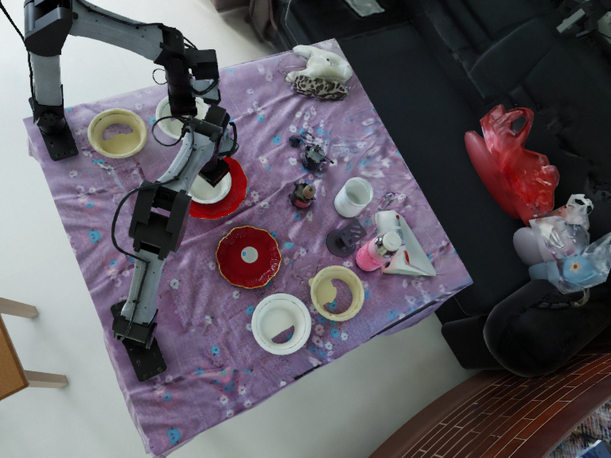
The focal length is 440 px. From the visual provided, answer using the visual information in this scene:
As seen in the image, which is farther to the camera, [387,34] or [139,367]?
[387,34]

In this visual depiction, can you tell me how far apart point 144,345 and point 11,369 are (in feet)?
1.900

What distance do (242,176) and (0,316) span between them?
0.847m

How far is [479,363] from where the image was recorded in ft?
6.206

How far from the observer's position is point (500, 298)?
174.4 cm

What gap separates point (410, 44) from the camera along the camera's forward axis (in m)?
2.053

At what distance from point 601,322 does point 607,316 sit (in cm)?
3.8

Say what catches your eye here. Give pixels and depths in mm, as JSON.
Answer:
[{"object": "beige bowl", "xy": [123, 145], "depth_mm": 1239}, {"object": "red plate", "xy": [246, 245], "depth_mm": 1229}, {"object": "white bowl", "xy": [278, 308], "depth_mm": 1193}, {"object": "white plastic jar", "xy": [354, 196], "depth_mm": 1353}]

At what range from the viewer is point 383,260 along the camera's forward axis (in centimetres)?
117.6

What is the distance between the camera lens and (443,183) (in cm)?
185.1

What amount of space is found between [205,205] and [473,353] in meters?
1.346

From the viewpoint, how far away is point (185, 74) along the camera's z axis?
1.057m

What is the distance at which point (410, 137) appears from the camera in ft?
6.186

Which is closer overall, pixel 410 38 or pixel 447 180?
pixel 447 180

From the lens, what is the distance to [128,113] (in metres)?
1.226

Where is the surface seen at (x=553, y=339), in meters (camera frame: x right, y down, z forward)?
(0.867, 0.385, 1.535)

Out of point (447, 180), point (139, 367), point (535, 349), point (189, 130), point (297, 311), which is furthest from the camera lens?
point (447, 180)

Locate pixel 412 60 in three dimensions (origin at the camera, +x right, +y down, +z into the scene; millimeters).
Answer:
(494, -781, 2027)
